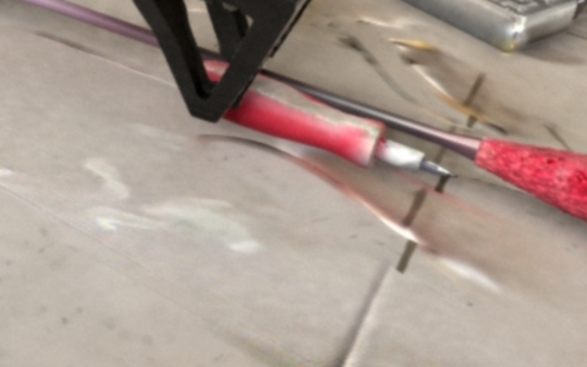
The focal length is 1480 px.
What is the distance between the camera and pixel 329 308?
1.480 ft

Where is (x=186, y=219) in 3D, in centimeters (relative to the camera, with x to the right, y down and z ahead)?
(-3.5, 1.2, 47.9)

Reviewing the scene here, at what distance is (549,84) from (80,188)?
0.253 metres

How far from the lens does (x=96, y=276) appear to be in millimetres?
438

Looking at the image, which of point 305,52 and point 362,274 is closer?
point 362,274

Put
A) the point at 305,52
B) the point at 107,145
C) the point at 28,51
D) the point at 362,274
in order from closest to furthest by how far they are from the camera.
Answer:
the point at 362,274, the point at 107,145, the point at 28,51, the point at 305,52

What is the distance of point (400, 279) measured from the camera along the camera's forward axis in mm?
476

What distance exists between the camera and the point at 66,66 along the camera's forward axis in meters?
0.558

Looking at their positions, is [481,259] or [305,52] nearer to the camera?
[481,259]

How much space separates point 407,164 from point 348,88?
0.247ft

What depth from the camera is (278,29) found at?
472mm

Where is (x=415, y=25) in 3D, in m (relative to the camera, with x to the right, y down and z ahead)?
(0.056, -0.072, 0.678)

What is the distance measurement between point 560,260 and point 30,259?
18.5cm

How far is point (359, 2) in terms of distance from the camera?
68.8cm

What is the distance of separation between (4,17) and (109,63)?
5.0 cm

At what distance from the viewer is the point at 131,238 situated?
46.1 cm

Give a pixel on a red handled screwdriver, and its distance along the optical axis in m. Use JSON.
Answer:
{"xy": [285, 118], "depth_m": 0.537}

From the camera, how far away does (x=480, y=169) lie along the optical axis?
56.1 centimetres
